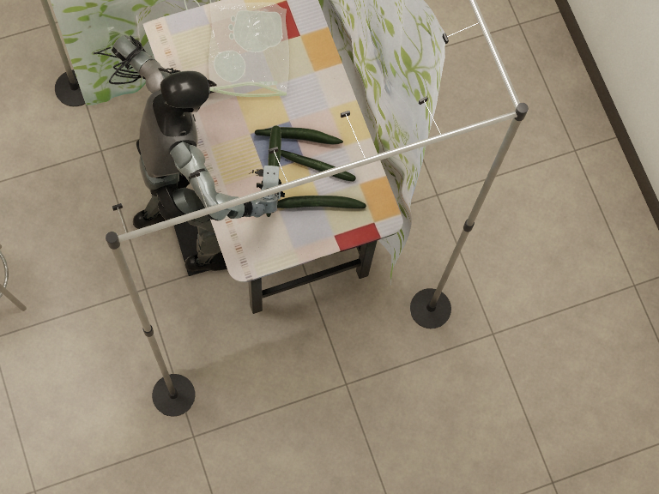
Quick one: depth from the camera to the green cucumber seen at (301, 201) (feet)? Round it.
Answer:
Around 13 feet
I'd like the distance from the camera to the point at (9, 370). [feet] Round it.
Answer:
Around 15 feet
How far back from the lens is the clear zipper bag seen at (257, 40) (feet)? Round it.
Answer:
Around 14 feet
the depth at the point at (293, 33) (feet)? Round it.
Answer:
Around 14 feet
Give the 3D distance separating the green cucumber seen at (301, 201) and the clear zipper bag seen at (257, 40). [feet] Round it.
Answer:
Around 2 feet
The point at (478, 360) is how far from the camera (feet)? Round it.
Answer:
Around 16 feet
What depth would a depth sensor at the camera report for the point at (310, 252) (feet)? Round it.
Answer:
Around 13 feet
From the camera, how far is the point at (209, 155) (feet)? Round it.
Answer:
Around 14 feet
